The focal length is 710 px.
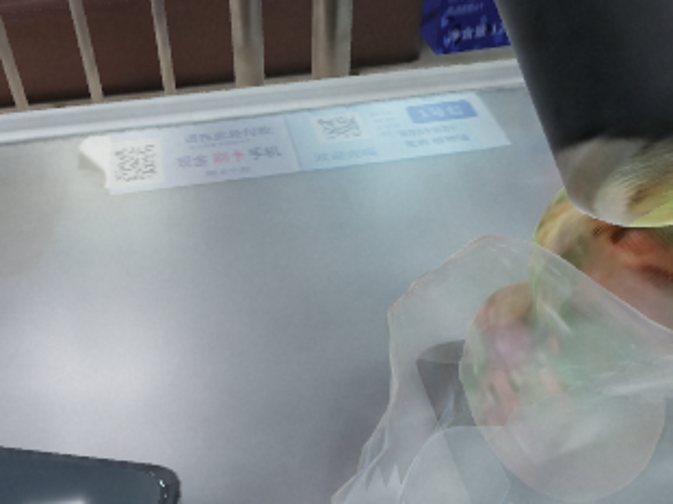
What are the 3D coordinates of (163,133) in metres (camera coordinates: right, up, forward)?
(-0.143, 0.098, 0.570)

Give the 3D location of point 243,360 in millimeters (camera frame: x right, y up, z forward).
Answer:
(-55, -62, 407)

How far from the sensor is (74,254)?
18.28 inches

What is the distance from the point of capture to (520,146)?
57.2 cm

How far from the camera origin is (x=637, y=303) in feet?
0.823

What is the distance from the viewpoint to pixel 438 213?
0.509m

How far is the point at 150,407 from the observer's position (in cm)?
38.1

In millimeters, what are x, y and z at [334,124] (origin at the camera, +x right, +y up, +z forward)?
(-3, 106, 587)

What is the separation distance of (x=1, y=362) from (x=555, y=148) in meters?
0.345

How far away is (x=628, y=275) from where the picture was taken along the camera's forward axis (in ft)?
0.829

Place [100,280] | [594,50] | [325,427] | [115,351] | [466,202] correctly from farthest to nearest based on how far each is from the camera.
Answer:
[466,202] > [100,280] > [115,351] > [325,427] > [594,50]

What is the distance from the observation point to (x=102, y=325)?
1.381 ft

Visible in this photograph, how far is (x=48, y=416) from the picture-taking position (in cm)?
37.4

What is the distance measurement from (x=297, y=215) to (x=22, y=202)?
20.2 centimetres

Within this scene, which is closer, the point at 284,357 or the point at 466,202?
the point at 284,357

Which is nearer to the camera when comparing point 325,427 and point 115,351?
point 325,427

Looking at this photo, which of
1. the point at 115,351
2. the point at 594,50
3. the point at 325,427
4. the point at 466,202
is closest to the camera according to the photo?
the point at 594,50

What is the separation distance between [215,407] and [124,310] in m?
0.094

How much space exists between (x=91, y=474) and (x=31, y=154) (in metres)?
0.397

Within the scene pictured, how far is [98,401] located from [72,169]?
0.220m

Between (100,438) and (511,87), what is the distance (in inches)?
18.07

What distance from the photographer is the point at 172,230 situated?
0.485 metres

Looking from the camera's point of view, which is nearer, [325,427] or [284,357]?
[325,427]
